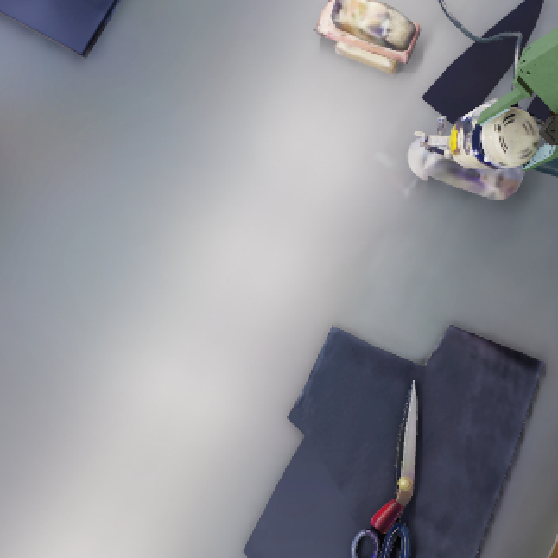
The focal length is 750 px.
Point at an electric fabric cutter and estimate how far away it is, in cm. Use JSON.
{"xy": [503, 144], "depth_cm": 87.1}
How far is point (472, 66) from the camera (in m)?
1.134
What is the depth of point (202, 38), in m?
1.148
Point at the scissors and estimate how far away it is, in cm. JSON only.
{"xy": [408, 424], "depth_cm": 104.5}
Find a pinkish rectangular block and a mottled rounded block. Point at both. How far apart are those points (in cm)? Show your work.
Pinkish rectangular block: pixel (327, 28), depth: about 110.0 cm
Mottled rounded block: pixel (351, 9), depth: about 105.8 cm
Difference in the image plane: about 4.0 cm
Depth difference = 110.0 - 105.8 = 4.2 cm
Total distance = sqrt(difference in the image plane^2 + depth difference^2) = sqrt(4.0^2 + 4.2^2) = 5.8 cm
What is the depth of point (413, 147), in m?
1.069
